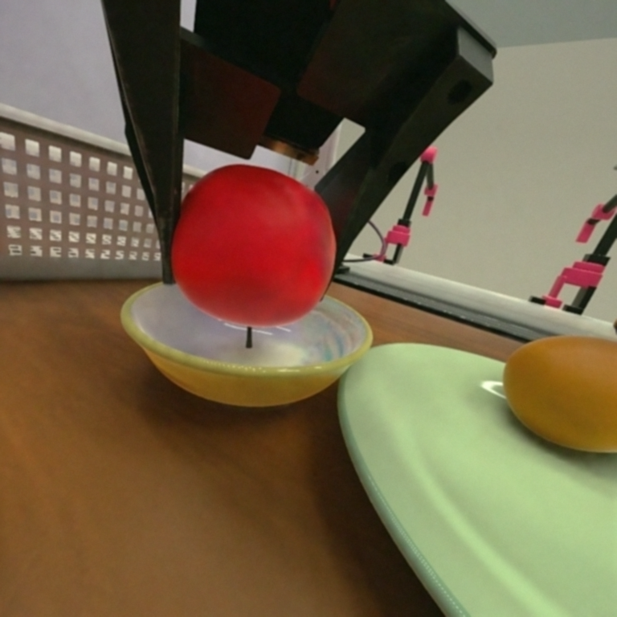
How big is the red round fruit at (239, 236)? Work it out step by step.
Physical size: about 6.9 cm
Endpoints: (186, 194), (319, 301)
Size in pixels = sqrt((319 - 186)^2 + (301 - 194)^2) = 171 px
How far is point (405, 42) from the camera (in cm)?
9.3
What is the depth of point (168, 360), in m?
0.09
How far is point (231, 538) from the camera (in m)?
0.07
